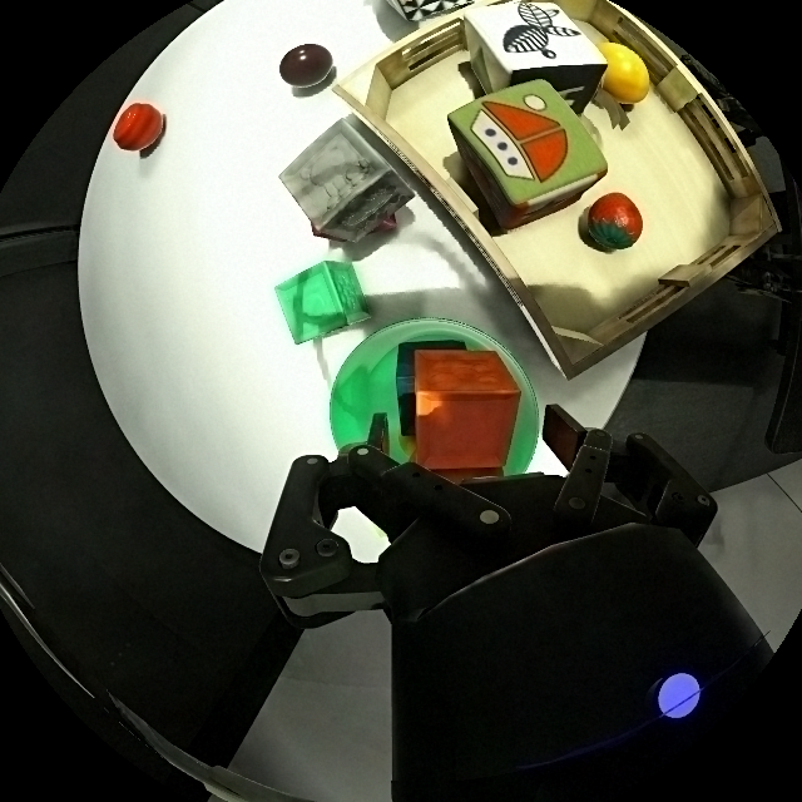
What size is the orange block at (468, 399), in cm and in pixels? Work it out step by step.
Physical size ~ 7.4 cm
Opposite edges: (468, 349), (468, 468)
Apparent size = 468 - 349 = 119 px
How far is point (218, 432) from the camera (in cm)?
39.5
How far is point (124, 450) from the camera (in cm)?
57.8
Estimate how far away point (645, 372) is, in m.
0.844
